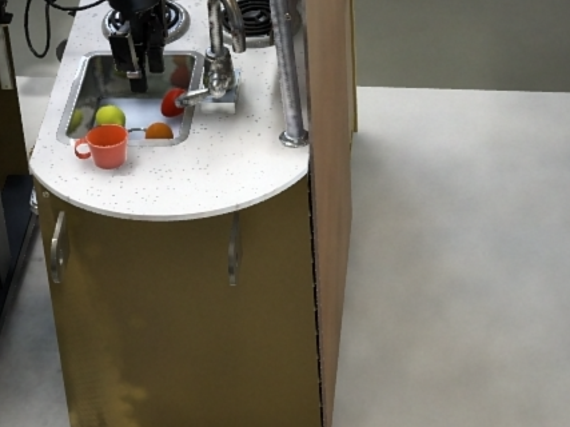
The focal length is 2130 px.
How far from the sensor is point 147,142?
2.96 meters

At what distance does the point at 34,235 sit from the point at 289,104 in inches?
38.55

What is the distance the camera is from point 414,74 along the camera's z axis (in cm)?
413.0

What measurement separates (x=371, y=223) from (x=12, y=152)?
26.13 inches

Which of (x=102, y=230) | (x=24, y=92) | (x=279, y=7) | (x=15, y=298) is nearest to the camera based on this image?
(x=279, y=7)

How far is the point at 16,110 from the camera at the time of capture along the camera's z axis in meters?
3.80

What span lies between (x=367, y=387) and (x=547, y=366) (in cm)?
28.9

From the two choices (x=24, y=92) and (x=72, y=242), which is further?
(x=24, y=92)

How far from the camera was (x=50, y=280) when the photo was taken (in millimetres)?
3106

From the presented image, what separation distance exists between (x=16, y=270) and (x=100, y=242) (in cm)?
60.3

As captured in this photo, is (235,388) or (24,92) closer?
(235,388)

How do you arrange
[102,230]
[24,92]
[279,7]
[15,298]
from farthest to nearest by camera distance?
[24,92] → [15,298] → [102,230] → [279,7]

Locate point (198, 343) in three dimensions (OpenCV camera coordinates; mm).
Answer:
(-128, 192, 3153)

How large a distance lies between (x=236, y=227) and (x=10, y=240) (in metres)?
0.81

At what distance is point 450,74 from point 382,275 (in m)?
0.65

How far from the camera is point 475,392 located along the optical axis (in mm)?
3356

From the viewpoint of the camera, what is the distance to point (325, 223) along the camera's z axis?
3.14 metres

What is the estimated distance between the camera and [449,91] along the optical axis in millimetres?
4073

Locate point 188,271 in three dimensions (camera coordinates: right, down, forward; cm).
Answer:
(-13.9, 8.4, 307.5)

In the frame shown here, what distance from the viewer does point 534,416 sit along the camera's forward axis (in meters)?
3.30

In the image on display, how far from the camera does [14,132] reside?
12.539ft

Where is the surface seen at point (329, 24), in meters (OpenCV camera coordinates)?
(0.066, -0.281, 3.185)
